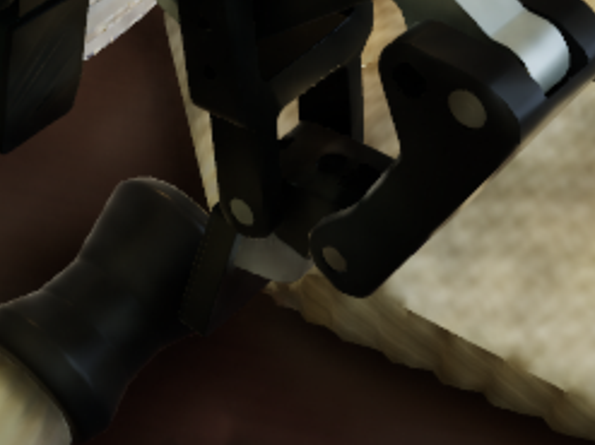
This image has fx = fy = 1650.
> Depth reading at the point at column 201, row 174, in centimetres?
approximately 36.9cm
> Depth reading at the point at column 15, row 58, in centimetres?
approximately 30.3cm
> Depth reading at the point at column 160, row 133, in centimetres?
approximately 37.3cm
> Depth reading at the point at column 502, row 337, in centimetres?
approximately 31.9cm
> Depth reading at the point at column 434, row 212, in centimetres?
approximately 24.0cm
